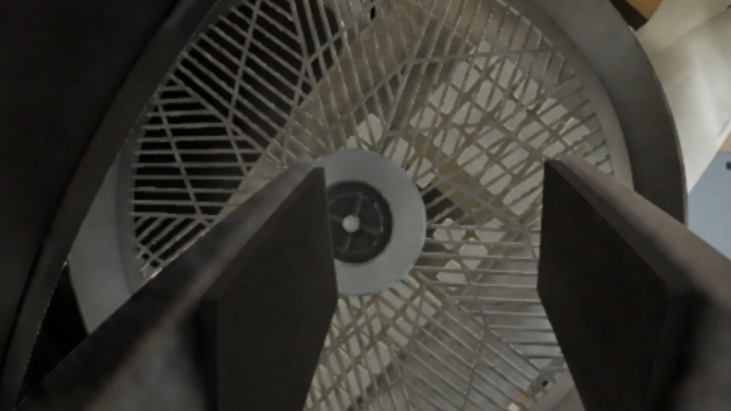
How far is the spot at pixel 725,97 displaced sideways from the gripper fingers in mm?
right 219 millimetres

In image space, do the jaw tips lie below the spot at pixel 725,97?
yes

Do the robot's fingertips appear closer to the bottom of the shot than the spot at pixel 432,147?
yes

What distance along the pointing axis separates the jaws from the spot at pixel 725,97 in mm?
223 millimetres

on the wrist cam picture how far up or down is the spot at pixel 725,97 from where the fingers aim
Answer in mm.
up 18 millimetres

